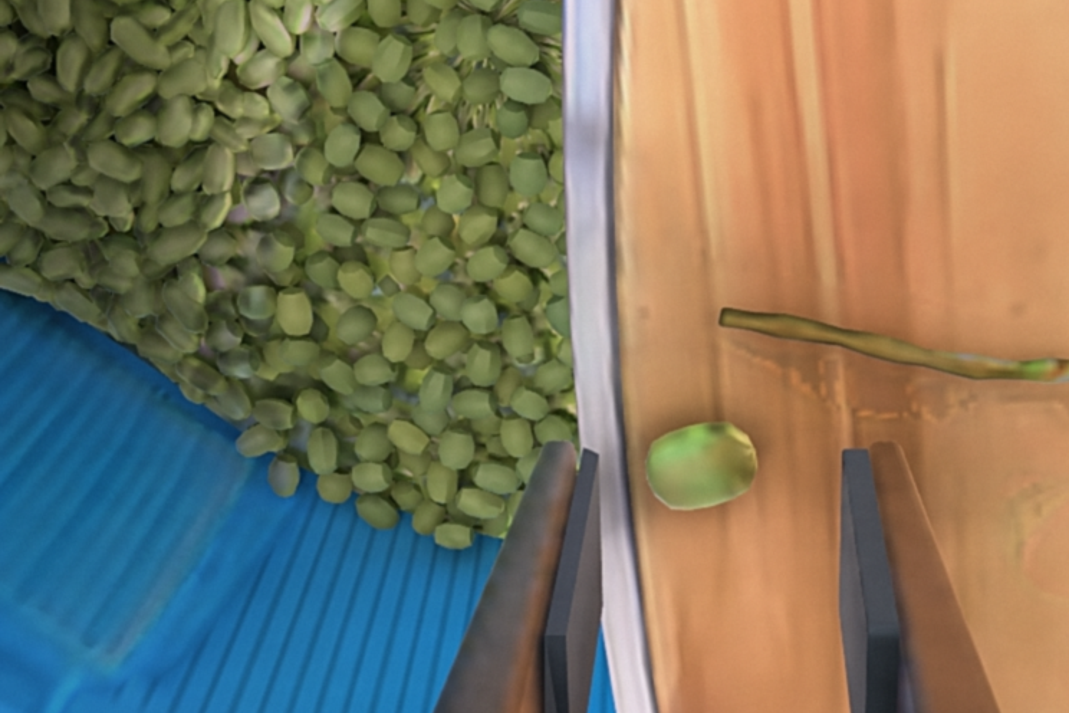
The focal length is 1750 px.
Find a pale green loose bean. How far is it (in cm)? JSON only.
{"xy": [723, 454], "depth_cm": 21.1}
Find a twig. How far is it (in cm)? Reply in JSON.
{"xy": [736, 319], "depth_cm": 20.9}
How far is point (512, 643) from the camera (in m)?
0.161
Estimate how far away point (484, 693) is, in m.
0.153
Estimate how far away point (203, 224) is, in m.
0.507
